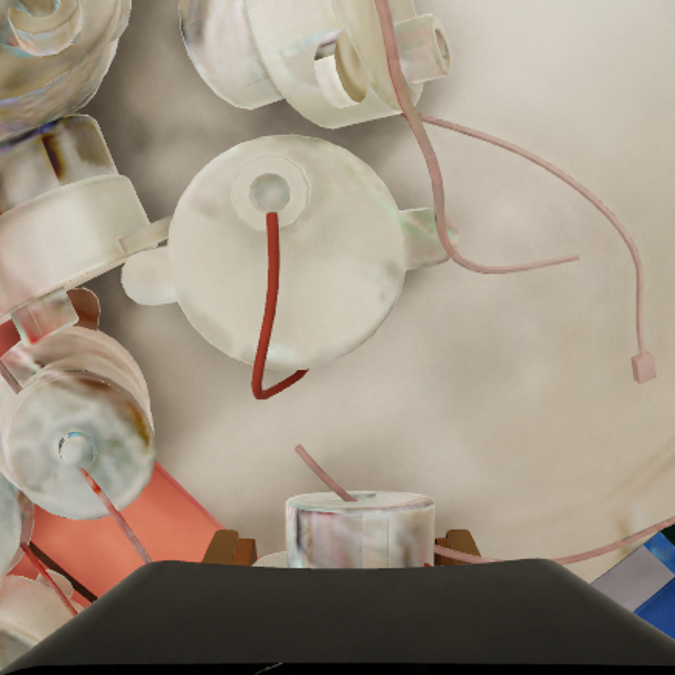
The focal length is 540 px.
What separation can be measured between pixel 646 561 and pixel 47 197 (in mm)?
596

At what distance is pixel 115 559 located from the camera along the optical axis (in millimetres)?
112

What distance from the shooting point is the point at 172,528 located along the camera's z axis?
10.9 cm

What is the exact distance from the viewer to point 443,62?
0.218ft

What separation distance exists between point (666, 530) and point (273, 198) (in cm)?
90.7

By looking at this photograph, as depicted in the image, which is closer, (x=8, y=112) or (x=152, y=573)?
(x=152, y=573)

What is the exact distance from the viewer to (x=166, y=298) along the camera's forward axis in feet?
0.233

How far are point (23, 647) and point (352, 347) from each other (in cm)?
10.3

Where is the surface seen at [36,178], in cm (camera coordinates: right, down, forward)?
(-4.3, -2.2, 6.7)

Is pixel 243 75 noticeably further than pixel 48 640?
Yes

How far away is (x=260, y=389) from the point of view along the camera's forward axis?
0.227ft

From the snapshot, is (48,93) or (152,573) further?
(48,93)

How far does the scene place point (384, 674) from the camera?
0.084 feet

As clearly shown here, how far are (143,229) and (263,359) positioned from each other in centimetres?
2.4

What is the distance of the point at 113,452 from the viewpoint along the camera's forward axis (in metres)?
0.077

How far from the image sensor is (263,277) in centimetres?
7.0

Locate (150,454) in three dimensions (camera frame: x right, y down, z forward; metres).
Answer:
(-0.028, 0.018, 0.079)
